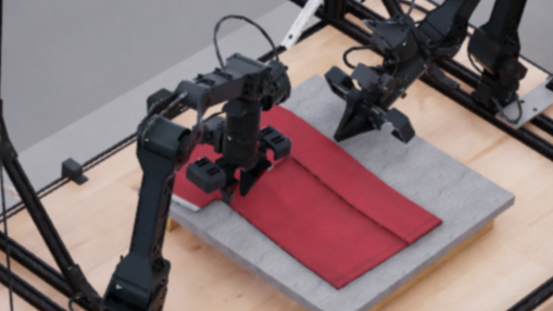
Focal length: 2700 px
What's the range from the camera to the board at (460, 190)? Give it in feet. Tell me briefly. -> Relative to the camera, the board at (460, 190) sits at a depth of 14.9 ft.
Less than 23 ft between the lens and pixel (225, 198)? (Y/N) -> Y.
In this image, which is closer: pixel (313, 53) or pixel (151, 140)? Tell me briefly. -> Between pixel (313, 53) and pixel (151, 140), the lens is nearest to pixel (151, 140).
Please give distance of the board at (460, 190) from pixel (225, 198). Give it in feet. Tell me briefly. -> The board at (460, 190) and pixel (225, 198) sit about 1.3 ft from each other.
